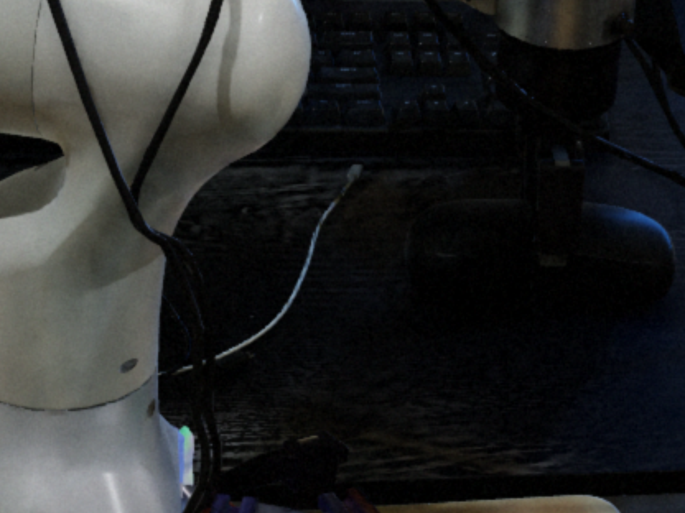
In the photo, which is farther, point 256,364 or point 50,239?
point 256,364

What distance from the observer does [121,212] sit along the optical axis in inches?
102.23

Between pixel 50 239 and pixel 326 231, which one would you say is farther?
pixel 326 231

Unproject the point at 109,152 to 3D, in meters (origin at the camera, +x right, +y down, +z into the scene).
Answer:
(-0.115, -0.052, 2.525)

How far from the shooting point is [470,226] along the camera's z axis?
125.81 inches

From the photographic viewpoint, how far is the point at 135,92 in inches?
100.59

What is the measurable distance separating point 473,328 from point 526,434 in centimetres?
12.6

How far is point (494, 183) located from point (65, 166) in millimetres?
776

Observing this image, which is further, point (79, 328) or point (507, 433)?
point (507, 433)

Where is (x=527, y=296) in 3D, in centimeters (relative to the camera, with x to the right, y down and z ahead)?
(11.5, 2.5, 319.7)

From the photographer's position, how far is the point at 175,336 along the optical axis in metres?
3.154

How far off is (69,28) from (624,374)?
689 mm

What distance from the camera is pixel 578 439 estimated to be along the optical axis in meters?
3.073

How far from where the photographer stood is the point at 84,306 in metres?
2.630

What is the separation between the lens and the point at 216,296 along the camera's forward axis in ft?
10.492

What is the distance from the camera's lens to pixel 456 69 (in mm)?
3410

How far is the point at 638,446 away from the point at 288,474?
0.820 feet

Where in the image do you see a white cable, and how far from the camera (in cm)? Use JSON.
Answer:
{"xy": [353, 173], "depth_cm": 332.6}
